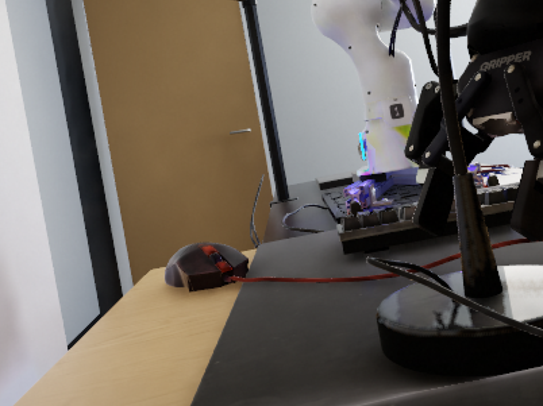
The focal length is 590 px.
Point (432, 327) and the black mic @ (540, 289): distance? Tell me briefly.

Around 2.7 inches, point to point.

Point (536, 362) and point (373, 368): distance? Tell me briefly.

Around 3.2 inches, point to point.

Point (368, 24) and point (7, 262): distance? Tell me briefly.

Around 31.4 inches, point to point.

